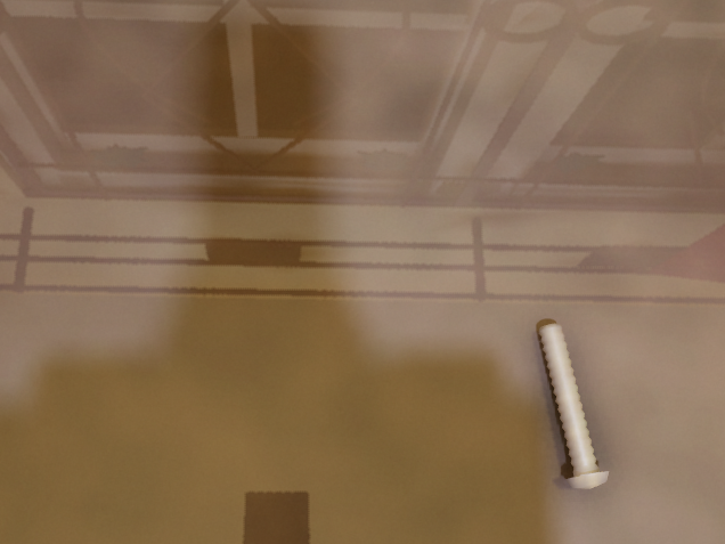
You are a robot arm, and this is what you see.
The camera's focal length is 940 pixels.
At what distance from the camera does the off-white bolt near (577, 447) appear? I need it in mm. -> Around 178 mm
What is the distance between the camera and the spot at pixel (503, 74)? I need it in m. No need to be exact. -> Around 0.20 m
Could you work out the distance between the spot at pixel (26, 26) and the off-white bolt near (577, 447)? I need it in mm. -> Around 140 mm
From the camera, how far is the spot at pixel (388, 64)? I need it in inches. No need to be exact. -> Around 8 in
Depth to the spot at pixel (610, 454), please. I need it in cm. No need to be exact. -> Around 18 cm
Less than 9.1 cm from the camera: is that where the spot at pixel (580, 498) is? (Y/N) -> N
